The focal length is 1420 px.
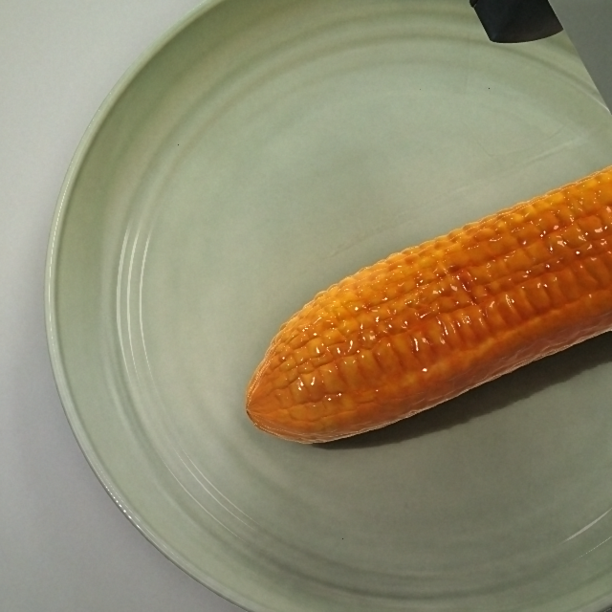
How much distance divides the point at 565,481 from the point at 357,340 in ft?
0.228

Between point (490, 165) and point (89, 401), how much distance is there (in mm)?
128

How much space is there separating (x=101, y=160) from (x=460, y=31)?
109 millimetres

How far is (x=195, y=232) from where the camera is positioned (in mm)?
397

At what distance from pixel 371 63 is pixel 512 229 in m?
0.083

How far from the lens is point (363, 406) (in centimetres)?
34.8

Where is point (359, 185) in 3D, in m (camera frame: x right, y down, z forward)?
(0.015, -0.034, 0.396)

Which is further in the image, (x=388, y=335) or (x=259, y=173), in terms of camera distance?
(x=259, y=173)

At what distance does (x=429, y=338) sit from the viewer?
344mm

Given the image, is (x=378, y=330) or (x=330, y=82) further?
(x=330, y=82)

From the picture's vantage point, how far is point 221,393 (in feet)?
1.255

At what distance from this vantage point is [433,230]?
39.0 cm

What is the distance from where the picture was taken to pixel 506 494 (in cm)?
36.8

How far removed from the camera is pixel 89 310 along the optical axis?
382 millimetres

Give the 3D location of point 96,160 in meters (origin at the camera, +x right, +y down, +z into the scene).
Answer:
(-0.057, -0.040, 0.386)

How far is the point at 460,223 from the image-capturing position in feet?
1.280

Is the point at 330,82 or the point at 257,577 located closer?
the point at 257,577

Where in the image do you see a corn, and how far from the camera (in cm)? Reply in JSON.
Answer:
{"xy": [452, 291], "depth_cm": 34.6}
